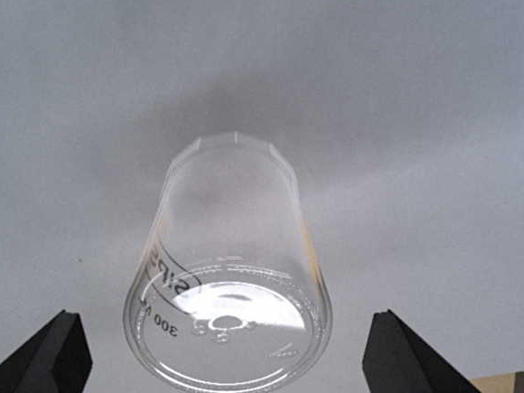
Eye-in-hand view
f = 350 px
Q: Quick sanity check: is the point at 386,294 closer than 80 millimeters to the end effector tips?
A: Nope.
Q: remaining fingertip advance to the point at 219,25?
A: Roughly 7.6 centimeters.
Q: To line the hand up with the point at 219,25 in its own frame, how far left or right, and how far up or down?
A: Left 0.4 centimeters, then up 9.3 centimeters.
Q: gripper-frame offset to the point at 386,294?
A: Right 10.6 centimeters, then down 7.5 centimeters, then forward 7.6 centimeters.
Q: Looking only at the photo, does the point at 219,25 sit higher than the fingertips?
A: Yep.
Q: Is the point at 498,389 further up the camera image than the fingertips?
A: Nope.
